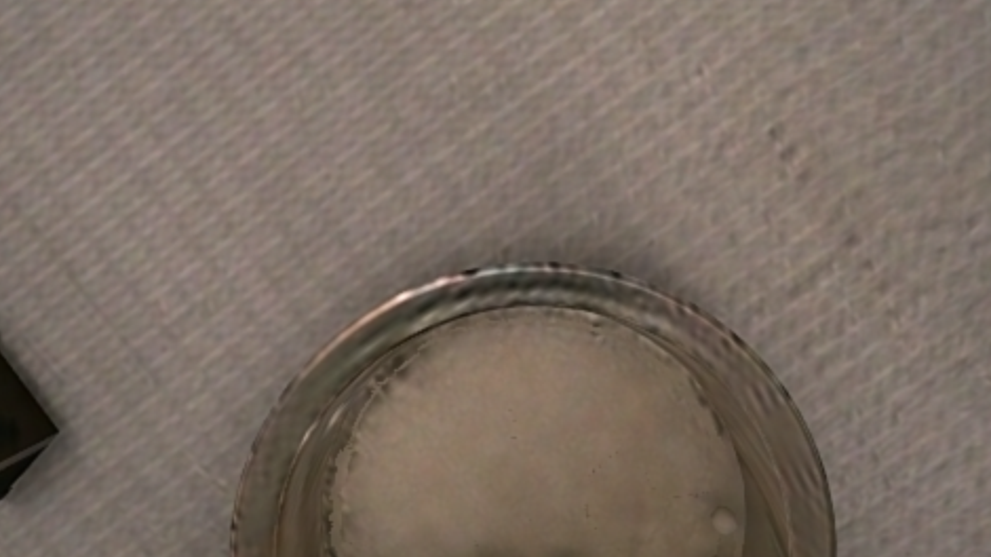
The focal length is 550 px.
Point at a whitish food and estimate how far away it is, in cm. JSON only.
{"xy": [530, 498], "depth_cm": 13.9}
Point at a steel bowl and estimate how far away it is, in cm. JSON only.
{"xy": [289, 501], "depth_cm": 12.6}
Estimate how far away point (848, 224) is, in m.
0.158
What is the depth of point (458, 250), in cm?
15.8
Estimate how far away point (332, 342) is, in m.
0.118
